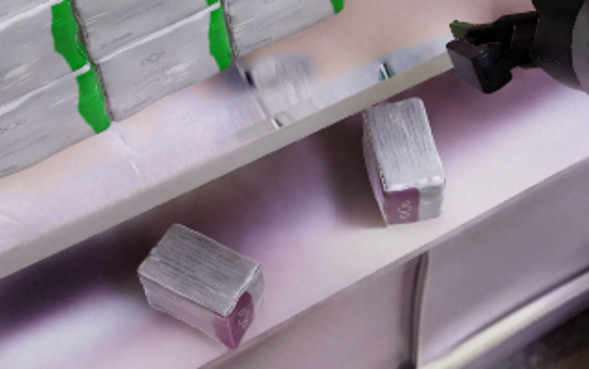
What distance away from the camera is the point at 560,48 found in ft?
2.43

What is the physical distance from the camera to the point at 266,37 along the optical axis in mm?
908

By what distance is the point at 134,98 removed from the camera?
87.9 cm

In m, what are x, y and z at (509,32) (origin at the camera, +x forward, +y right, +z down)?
(0.824, 0.145, -0.103)

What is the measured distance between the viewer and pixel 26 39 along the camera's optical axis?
0.77 metres

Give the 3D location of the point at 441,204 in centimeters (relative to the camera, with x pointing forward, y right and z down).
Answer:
(119.6, 14.3, 2.0)

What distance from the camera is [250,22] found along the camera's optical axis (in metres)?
0.88

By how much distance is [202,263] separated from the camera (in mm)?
1125

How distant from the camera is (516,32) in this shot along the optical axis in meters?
0.80

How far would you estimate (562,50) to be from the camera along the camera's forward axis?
0.74 metres

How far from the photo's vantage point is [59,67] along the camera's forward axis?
0.81m
